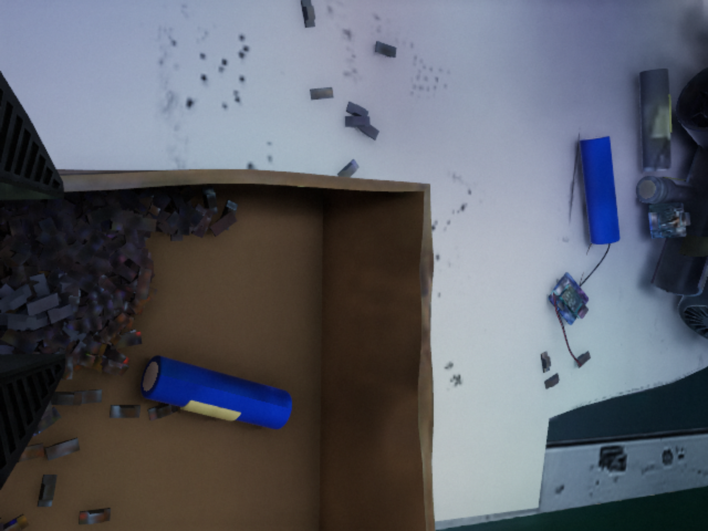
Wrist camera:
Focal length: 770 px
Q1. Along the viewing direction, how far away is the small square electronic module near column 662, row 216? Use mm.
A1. 535

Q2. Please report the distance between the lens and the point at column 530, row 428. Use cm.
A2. 49.3

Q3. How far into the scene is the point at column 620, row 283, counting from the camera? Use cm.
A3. 53.9

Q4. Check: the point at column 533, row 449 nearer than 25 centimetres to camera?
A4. No.

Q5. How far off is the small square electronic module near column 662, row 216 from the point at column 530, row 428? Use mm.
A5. 176

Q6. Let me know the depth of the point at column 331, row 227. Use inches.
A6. 15.0

